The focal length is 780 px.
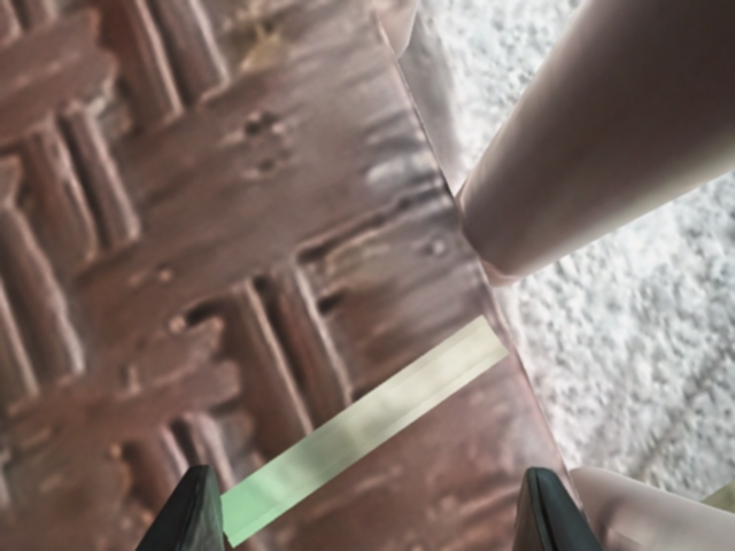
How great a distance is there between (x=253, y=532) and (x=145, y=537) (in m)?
0.032

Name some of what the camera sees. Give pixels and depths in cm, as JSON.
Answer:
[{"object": "thin flat strip", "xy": [461, 367], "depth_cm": 13.2}]

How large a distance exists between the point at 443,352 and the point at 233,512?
0.044 meters

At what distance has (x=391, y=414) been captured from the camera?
131 millimetres

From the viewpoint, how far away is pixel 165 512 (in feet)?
0.339

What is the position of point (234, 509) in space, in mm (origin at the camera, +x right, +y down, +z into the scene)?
(-22, 39, 129)

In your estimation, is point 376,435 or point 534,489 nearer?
point 534,489

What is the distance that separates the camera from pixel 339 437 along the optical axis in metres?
0.130

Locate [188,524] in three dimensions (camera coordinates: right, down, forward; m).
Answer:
(-0.023, 0.033, 0.102)

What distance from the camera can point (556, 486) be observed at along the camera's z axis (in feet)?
0.358

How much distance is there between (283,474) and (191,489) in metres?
0.024

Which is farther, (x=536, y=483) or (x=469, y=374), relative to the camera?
(x=469, y=374)

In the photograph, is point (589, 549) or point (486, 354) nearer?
point (589, 549)

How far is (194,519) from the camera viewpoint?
0.102 metres

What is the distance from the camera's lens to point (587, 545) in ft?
0.320

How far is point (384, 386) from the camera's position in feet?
0.429

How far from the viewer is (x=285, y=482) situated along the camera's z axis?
0.129 metres
